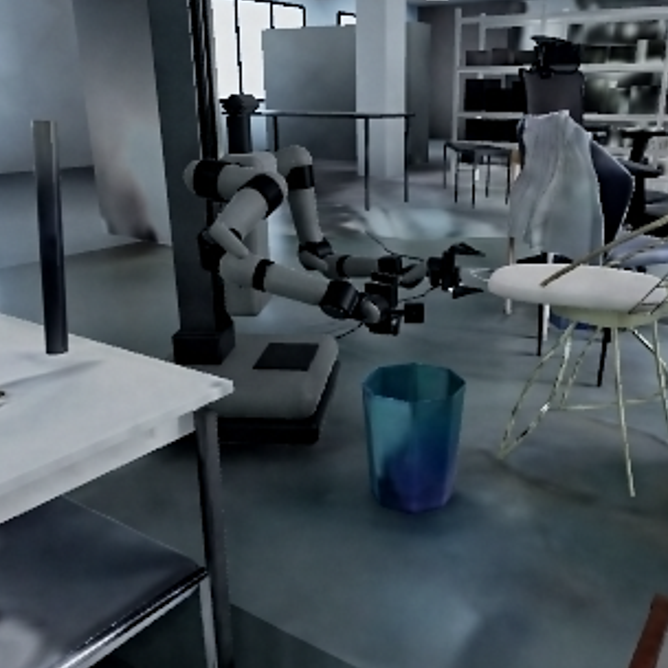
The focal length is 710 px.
### What is the distance between the camera and the blue grey chair at [605, 165]?
1.95m

### Does the gap between the lens and pixel [273, 190] exceed 4m?
No

### Find the distance between the teal waste bin at [409, 442] and the blue grey chair at [605, 165].
1.03m

### Depth-wise, pixel [605, 458] or pixel [196, 640]: which comes first?
Pixel [196, 640]

### Depth to the teal waste bin at [409, 442], please.
1.52m

### Depth to the white garment at [559, 216], please.
2.05m

### Is pixel [332, 473] or the yellow wire chair at [614, 319] the nearer one?
The yellow wire chair at [614, 319]

